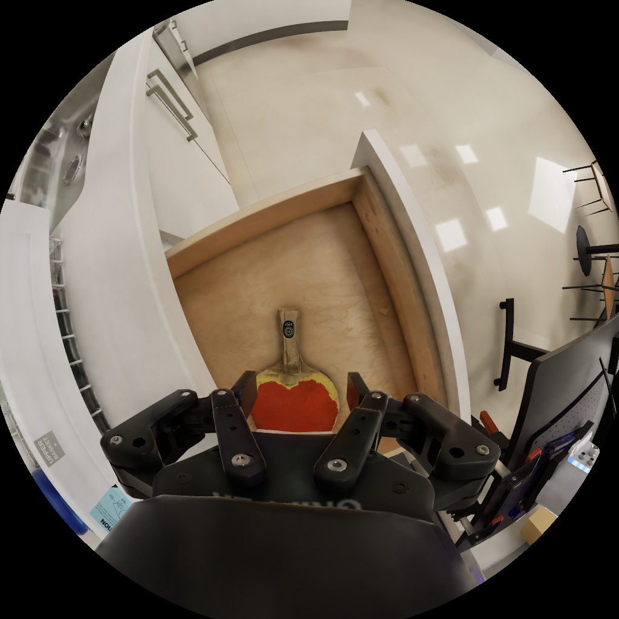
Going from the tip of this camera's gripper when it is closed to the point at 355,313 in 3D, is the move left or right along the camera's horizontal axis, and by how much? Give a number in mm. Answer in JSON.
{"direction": "right", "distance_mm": 77}

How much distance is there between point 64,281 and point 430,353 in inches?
20.18

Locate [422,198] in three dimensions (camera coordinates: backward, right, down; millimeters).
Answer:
(-987, 603, -593)

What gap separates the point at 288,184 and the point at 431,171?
0.816 m

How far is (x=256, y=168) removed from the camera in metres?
0.975

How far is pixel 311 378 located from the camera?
33.4cm

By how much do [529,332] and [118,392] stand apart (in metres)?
2.028

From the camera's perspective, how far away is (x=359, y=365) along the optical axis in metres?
0.346

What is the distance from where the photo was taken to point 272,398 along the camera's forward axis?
0.339 m

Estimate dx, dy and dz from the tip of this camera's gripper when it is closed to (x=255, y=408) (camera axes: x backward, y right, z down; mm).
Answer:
(-192, -86, 117)

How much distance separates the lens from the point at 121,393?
0.607ft

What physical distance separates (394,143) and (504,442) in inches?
54.68

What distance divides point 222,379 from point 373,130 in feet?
1.403

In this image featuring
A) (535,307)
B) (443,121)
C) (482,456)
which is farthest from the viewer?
(535,307)

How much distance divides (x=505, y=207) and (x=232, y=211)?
5.444 feet

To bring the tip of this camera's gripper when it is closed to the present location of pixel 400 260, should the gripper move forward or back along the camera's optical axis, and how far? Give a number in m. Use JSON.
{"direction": "forward", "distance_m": 0.097}

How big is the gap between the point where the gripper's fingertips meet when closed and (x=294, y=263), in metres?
0.218

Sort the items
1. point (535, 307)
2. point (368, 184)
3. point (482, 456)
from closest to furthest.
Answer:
point (482, 456) → point (368, 184) → point (535, 307)

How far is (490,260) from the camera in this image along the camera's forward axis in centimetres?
101.3

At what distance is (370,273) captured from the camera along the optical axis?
0.332 meters

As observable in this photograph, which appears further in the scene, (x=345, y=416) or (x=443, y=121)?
(x=443, y=121)

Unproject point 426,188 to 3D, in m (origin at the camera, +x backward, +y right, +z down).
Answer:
(-0.981, 0.640, -0.663)

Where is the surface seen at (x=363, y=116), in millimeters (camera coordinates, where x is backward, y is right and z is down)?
(-939, 318, -1136)

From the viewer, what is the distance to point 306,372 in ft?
1.098

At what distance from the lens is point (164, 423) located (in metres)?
0.072

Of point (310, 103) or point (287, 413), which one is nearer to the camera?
point (287, 413)
